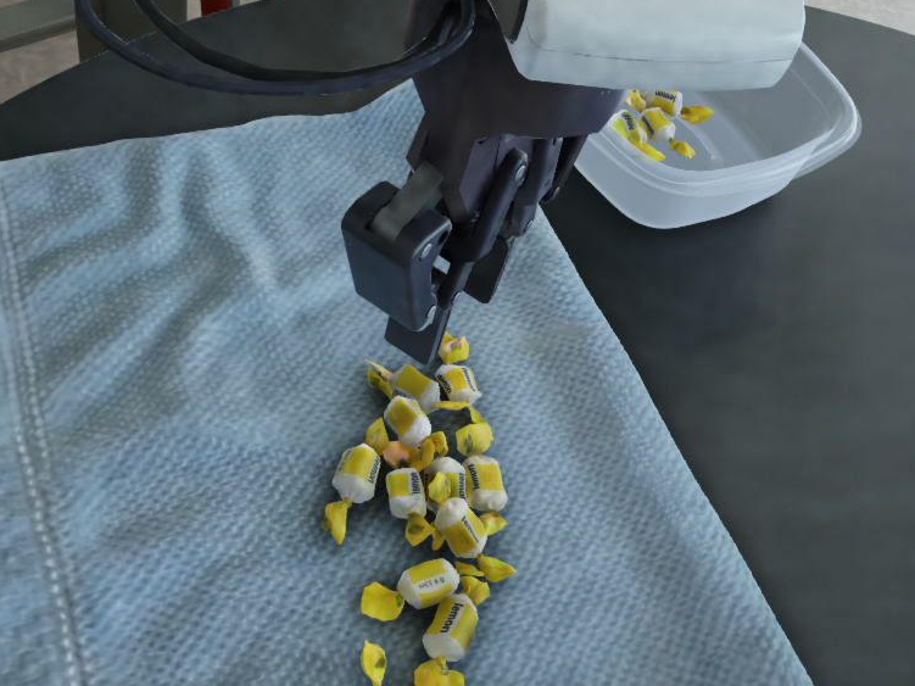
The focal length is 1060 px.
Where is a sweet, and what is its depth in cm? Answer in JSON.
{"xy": [479, 498], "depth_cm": 44.8}
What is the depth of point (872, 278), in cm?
59.3
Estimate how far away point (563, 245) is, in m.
0.57
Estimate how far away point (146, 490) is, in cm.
44.0
